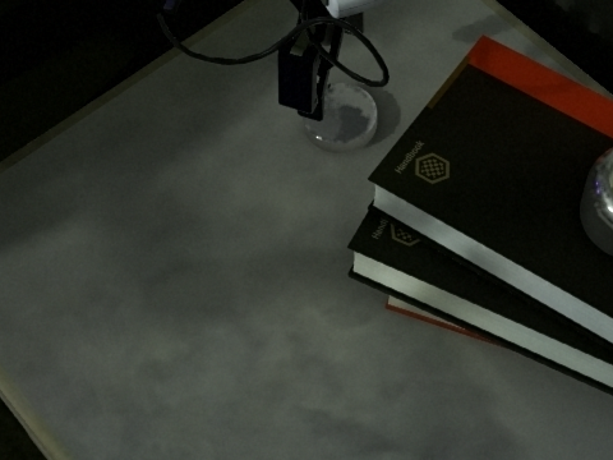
Prompt: depth from camera for the point at (x=533, y=382)
[inches]
Response: About 37.3in

Prompt: As seen in the photo, which lies farther from the camera: the point at (x=295, y=335) or the point at (x=143, y=3)?
Response: The point at (x=143, y=3)

Prompt: Find the real distance, not the image one, between the black book seen at (x=498, y=313) and the point at (x=533, y=382). [inches]
Response: About 3.6in

